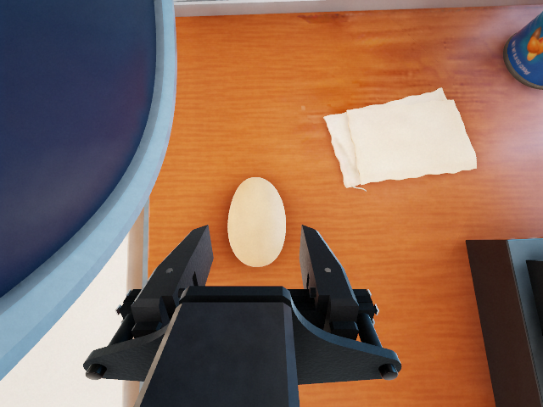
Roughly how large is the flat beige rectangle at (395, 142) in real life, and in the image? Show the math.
Physical span ≈ 12.1 cm
Opposite edges: (336, 157), (464, 126)
Apparent span = sqrt((464 - 336)^2 + (157 - 126)^2) = 132 px
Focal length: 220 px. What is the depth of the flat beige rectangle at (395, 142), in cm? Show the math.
Distance = focal length * physical span / apparent span = 220 * 12.1 / 132 = 20.2 cm
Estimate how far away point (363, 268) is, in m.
0.180
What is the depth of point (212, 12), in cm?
21.5
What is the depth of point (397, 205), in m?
0.190
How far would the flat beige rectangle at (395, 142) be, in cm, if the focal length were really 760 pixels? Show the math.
Distance = focal length * physical span / apparent span = 760 * 12.1 / 132 = 69.7 cm
